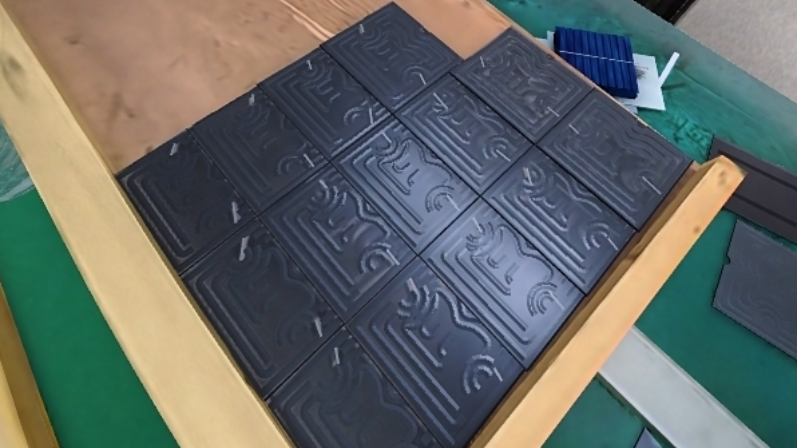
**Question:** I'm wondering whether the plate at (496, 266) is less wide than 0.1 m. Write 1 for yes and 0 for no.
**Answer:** 1

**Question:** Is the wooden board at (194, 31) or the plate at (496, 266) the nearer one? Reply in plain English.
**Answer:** The plate is nearer the lens.

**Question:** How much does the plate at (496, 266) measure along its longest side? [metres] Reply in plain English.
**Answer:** Around 0.079 m long.

